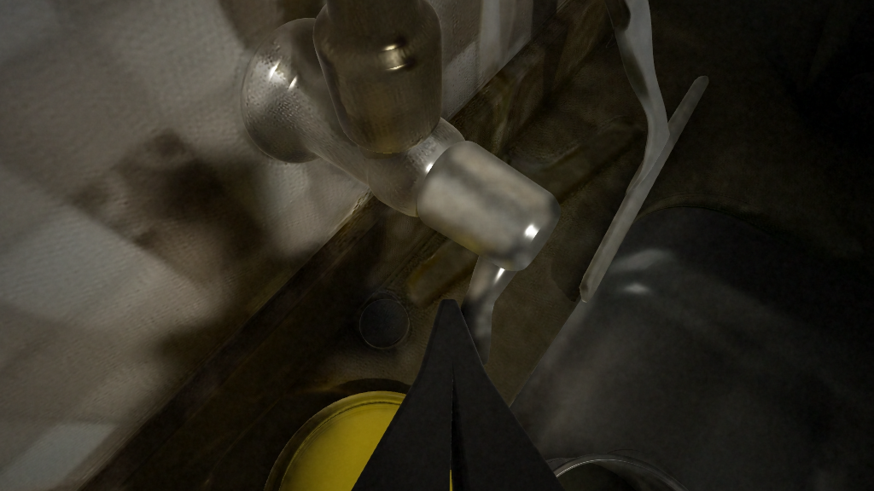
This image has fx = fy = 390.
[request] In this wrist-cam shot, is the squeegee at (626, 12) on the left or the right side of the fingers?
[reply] Right
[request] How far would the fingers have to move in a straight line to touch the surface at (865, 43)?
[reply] ~25.4 centimetres
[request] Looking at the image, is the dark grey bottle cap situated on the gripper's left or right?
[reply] Left
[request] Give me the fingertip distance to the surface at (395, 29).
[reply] ~8.1 centimetres
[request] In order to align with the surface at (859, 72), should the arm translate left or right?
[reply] Right
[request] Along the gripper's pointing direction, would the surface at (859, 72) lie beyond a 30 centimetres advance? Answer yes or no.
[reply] No
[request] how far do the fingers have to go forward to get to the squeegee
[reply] ~15.1 centimetres
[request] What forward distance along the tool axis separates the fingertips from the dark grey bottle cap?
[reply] ~6.2 centimetres
